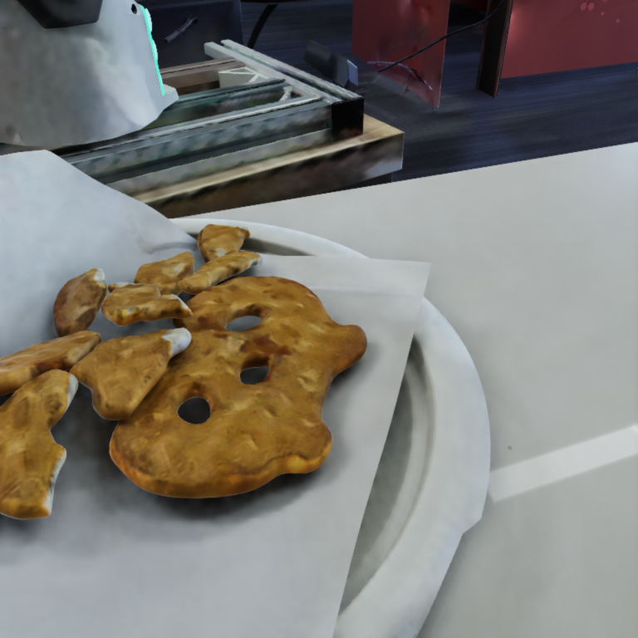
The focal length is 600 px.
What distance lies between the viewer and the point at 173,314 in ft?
0.424

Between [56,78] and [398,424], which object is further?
[56,78]

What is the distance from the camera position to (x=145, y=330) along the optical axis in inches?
5.74

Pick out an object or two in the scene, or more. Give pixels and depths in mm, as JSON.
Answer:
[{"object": "golden-brown food", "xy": [143, 306], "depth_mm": 129}]

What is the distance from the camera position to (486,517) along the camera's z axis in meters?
0.115

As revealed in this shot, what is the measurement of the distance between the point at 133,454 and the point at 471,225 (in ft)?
0.477

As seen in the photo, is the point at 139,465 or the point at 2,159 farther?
the point at 2,159

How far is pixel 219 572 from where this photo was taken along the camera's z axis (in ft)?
0.310

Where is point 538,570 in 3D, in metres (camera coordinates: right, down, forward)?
(0.039, 0.045, 0.107)

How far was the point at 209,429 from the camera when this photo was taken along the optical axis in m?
0.108

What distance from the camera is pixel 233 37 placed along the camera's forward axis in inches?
34.19

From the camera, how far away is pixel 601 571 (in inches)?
4.18

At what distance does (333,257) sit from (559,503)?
0.271ft

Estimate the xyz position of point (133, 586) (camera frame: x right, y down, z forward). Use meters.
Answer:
(-0.029, 0.042, 0.093)

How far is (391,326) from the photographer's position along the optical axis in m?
0.137

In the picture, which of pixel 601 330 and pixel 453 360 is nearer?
pixel 453 360

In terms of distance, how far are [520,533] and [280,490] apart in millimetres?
46

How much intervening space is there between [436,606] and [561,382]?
2.64 inches
